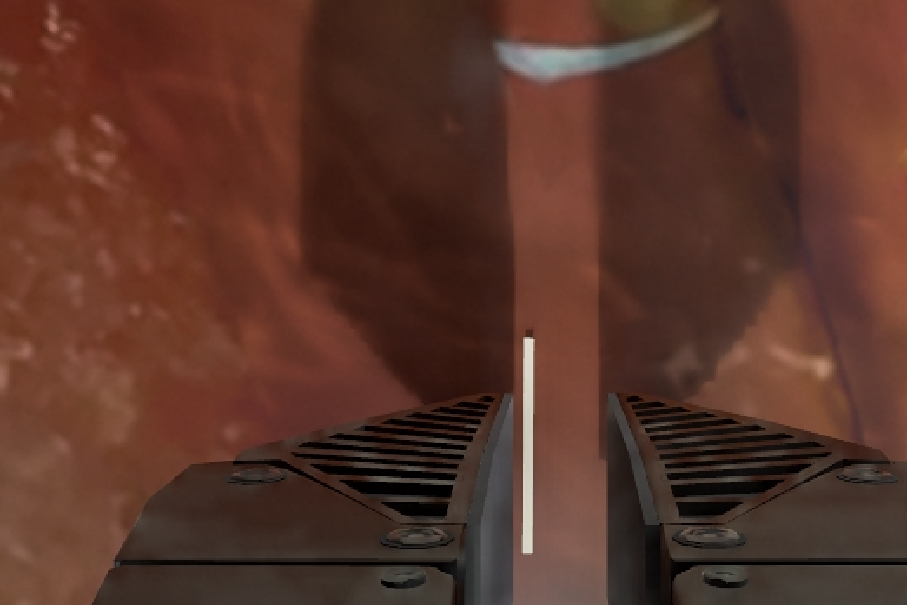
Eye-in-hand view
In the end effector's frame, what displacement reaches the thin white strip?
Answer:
0.005 m left, 0.015 m up, 0.021 m forward
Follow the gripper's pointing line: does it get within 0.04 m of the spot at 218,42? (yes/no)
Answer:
no
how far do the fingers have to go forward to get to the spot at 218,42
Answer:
approx. 0.022 m
